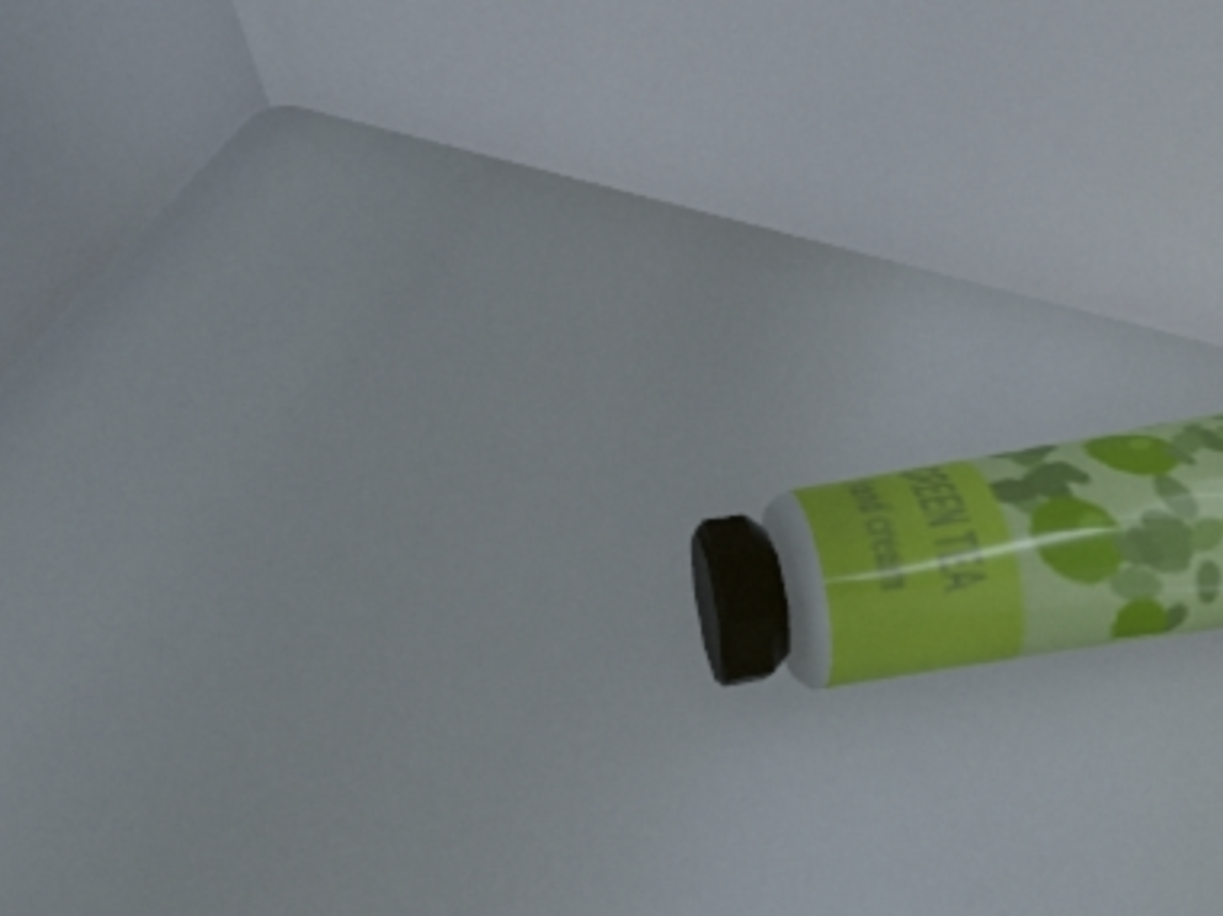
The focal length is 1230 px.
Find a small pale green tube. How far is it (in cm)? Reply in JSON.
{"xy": [1045, 555], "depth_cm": 14.3}
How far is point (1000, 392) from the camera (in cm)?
18.5
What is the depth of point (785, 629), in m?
0.14
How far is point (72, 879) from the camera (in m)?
0.14
